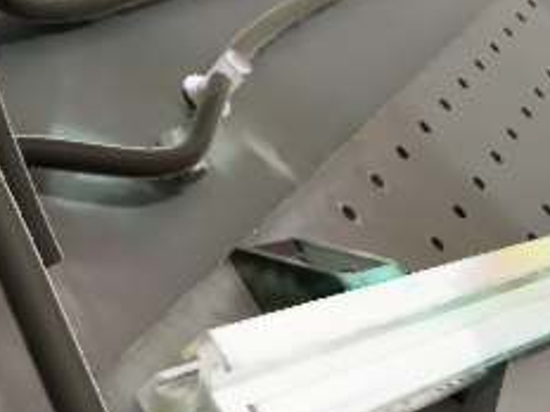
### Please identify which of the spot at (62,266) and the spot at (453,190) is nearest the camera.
In the comparison between the spot at (62,266) and the spot at (453,190), the closer to the camera is the spot at (62,266).

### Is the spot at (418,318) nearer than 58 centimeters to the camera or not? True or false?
true

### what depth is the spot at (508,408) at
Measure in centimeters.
The depth at the spot at (508,408) is 29.3 centimeters.

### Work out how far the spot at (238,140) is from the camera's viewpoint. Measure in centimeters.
The distance from the camera to the spot at (238,140) is 34.3 centimeters.

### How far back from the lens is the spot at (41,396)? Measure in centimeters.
The spot at (41,396) lies at roughly 23.6 centimeters from the camera.

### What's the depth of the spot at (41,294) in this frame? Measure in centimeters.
From the viewpoint of this photo, the spot at (41,294) is 21.2 centimeters away.

